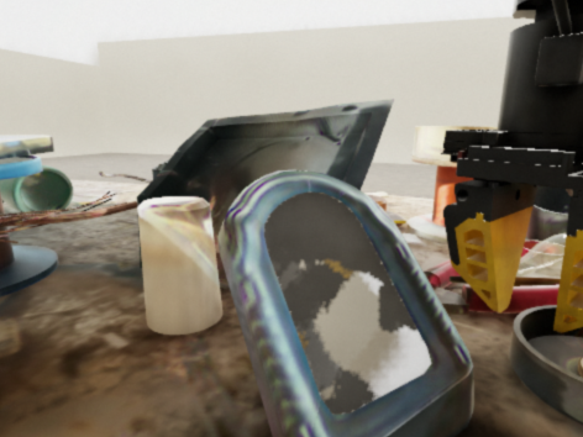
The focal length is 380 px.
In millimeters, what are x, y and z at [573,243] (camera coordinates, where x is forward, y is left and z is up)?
(153, -121, -11)

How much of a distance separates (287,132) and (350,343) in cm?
21.4

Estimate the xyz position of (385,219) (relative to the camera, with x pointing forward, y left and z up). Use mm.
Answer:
(181, -46, 0)

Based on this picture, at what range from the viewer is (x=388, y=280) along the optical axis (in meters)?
0.163

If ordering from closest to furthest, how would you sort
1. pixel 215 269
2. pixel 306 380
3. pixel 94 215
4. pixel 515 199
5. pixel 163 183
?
pixel 306 380 → pixel 515 199 → pixel 215 269 → pixel 94 215 → pixel 163 183

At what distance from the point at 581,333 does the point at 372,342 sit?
13.9 centimetres

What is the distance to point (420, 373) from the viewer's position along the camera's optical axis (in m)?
0.143

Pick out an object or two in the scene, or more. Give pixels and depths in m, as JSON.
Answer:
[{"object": "off-white cylinder", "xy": [177, 266], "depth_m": 0.207}]

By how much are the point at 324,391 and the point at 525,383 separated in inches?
3.99

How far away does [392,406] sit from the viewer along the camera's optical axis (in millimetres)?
129

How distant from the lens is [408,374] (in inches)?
5.53

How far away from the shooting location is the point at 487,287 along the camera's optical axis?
0.200 metres

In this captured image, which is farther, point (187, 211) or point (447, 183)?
point (447, 183)

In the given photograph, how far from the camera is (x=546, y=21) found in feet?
0.491

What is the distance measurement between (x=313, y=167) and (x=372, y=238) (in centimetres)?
11.3

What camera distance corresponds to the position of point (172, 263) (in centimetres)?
20.6

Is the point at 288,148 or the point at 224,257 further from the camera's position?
the point at 288,148

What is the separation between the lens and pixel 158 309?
0.699 feet
